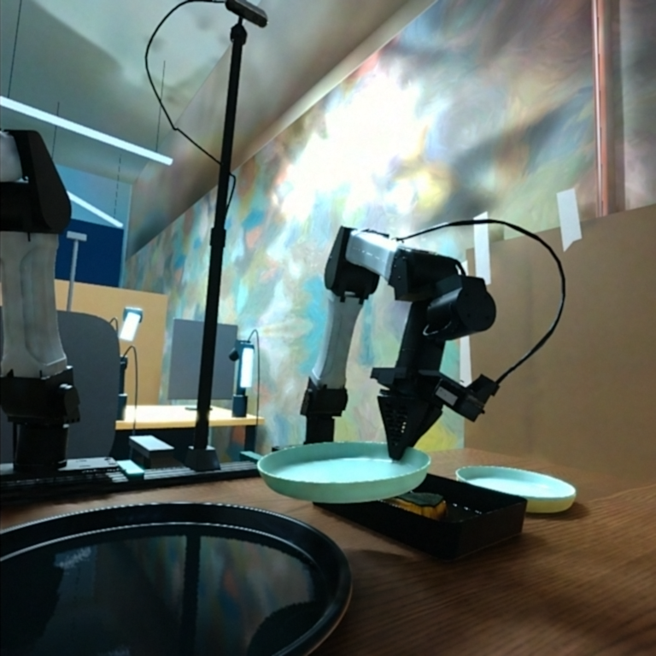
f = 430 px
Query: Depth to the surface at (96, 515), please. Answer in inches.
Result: 20.1 inches
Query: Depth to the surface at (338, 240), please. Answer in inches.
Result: 30.9 inches
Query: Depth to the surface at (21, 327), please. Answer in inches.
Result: 22.6 inches
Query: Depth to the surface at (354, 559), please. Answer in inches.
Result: 18.3 inches
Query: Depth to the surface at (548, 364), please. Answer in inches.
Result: 43.6 inches
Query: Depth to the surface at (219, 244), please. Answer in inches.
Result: 32.0 inches
